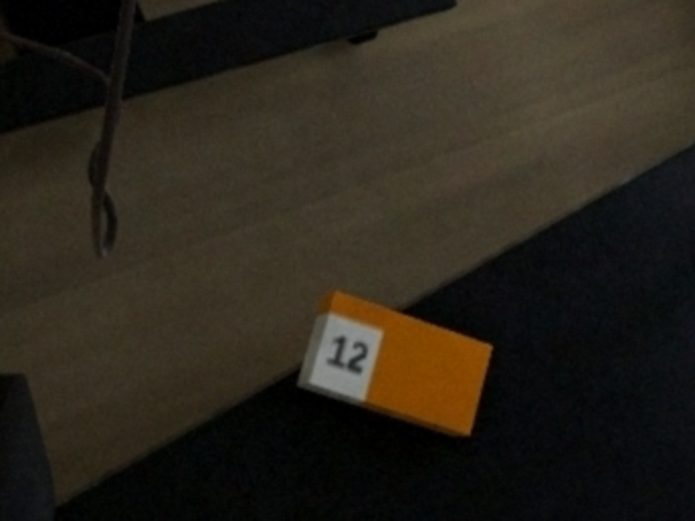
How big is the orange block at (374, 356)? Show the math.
Physical size: about 9.8 cm
Endpoints: (311, 336), (480, 391)
Size in pixels = sqrt((480 - 311)^2 + (391 - 336)^2) = 178 px
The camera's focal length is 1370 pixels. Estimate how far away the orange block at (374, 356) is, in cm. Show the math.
Depth = focal length * physical size / size in pixels = 1370 * 9.8 / 178 = 75.4 cm
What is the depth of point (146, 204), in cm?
113.3
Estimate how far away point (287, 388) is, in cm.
73.6
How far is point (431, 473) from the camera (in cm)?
76.1
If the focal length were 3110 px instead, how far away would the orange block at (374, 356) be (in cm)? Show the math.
Depth = focal length * physical size / size in pixels = 3110 * 9.8 / 178 = 171.2 cm
